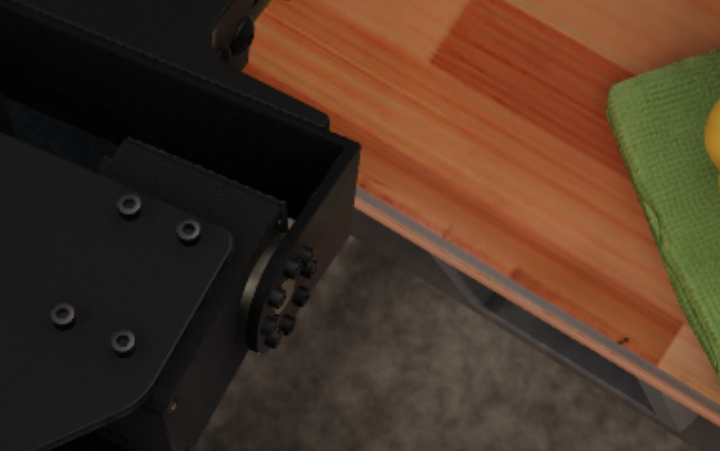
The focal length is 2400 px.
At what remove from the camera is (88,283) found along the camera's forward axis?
16.56 inches

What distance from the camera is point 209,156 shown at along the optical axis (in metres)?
0.465

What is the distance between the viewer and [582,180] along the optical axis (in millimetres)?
790

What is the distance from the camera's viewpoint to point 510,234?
2.596 feet

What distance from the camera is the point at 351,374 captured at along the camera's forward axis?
1.334 meters

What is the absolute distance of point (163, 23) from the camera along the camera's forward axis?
464mm

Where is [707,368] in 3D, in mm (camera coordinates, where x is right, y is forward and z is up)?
(110, 771, -45)

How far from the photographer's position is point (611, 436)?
1301 millimetres

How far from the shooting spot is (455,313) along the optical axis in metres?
1.331

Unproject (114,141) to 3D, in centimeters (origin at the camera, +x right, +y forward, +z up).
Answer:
(-4.9, 47.5, 1.7)

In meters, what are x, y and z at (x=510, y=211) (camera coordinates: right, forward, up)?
(0.049, 0.793, 0.005)

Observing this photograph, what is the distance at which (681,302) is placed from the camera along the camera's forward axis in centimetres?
77.4
